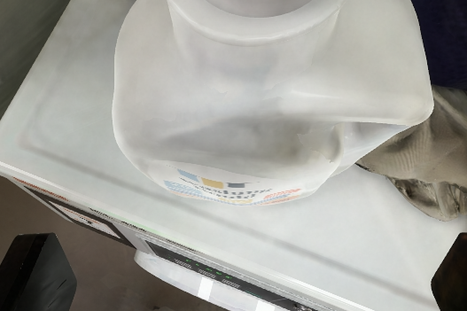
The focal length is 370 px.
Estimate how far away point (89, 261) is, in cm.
141.5
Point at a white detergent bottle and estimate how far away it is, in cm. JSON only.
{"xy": [312, 97], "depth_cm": 13.4}
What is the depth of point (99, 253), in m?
1.423
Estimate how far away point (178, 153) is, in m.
0.173
